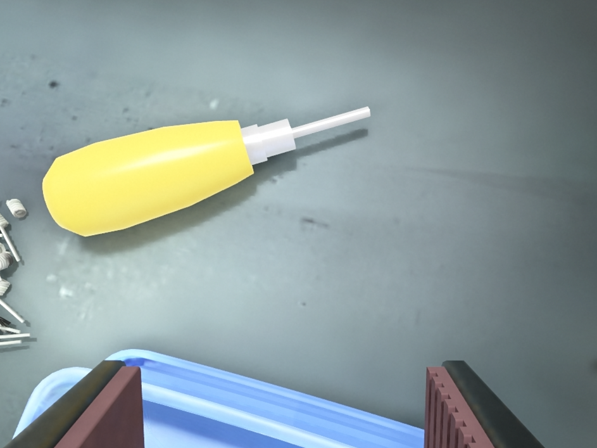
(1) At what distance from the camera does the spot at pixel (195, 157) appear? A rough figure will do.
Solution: 15 cm.
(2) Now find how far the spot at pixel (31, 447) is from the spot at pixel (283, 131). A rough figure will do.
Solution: 11 cm.
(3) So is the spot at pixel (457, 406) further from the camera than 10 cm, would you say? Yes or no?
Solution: No.
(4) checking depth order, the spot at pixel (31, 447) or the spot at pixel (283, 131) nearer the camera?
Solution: The spot at pixel (31, 447).
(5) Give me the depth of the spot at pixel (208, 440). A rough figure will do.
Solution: 15 cm.
